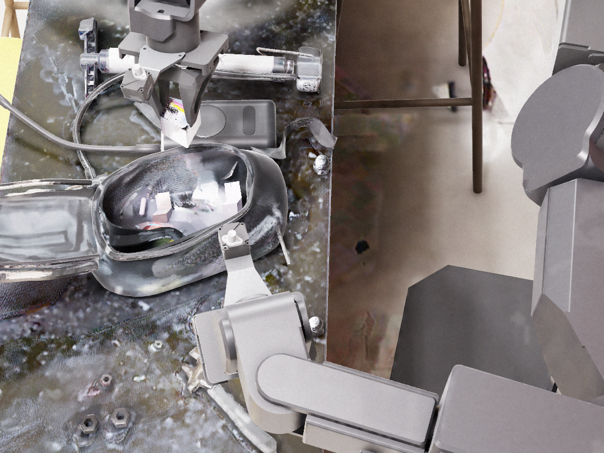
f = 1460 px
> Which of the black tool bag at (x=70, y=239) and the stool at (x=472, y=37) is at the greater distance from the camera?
The farther one is the stool.
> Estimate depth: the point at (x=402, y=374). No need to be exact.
2.5 meters from the camera.
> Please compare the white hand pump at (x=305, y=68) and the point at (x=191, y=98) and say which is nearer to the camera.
I'd say the point at (x=191, y=98).
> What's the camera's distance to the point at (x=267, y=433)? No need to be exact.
That's 1.6 meters.
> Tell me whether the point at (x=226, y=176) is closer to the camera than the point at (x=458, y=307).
Yes
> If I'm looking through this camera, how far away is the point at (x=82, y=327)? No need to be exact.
It's roughly 1.7 meters from the lens.
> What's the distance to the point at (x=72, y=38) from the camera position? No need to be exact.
Depth: 1.9 meters.
